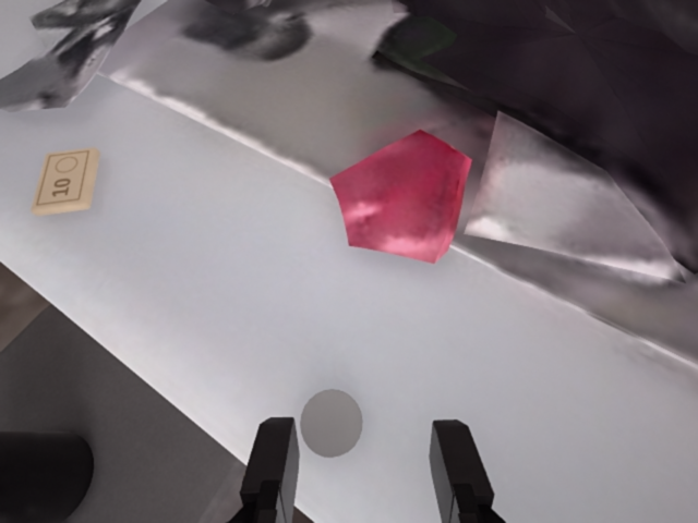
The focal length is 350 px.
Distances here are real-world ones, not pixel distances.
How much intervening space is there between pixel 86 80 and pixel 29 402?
621 mm

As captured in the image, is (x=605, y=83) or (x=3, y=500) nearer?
(x=605, y=83)

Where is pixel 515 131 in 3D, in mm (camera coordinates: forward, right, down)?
(179, 85, -66)

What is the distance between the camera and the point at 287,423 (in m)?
0.09

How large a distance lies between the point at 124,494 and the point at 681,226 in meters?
0.70

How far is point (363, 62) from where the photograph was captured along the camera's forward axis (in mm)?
220

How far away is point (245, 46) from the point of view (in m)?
0.23

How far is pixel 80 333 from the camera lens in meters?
0.62

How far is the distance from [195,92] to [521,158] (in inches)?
7.29

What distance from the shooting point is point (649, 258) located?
142 mm

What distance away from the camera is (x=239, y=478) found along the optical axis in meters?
0.55

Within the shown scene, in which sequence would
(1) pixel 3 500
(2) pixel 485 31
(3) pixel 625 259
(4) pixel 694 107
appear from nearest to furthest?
(3) pixel 625 259
(4) pixel 694 107
(2) pixel 485 31
(1) pixel 3 500

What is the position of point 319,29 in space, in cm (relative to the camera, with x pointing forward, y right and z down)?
(23.5, -2.0, -15.5)

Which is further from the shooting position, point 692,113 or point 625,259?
point 692,113

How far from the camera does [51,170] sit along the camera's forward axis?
177 mm

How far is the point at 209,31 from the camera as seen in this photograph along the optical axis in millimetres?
235

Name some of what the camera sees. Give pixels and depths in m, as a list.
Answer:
- grey disc (331, 435): 0.127 m
- beige rectangular slip (71, 175): 0.175 m
